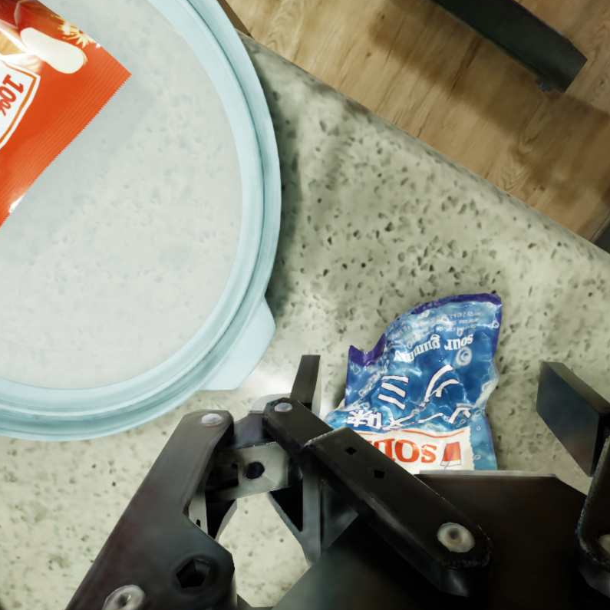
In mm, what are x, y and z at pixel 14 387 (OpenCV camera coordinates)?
(-135, 38, 207)

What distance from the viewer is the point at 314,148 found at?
0.519ft

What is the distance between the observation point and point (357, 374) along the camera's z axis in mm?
149

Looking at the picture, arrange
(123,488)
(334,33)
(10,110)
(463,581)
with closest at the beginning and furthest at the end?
1. (463,581)
2. (10,110)
3. (123,488)
4. (334,33)

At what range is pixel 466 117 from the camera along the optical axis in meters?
0.893

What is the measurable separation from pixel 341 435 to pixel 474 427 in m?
0.113

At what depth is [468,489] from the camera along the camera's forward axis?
85 millimetres

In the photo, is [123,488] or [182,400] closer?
[182,400]

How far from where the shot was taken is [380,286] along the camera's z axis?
171mm

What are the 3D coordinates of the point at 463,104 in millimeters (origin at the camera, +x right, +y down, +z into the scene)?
(388, -483, 887)

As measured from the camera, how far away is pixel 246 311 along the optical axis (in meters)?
0.169

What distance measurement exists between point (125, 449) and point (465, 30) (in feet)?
3.450

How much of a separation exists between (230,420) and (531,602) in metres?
0.073

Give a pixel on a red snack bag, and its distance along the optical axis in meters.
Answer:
(29, 83), 0.153 meters

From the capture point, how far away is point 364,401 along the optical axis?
177 mm

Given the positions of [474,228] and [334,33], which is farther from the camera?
[334,33]

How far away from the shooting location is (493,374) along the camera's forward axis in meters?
0.163

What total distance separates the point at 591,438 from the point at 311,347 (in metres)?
0.109
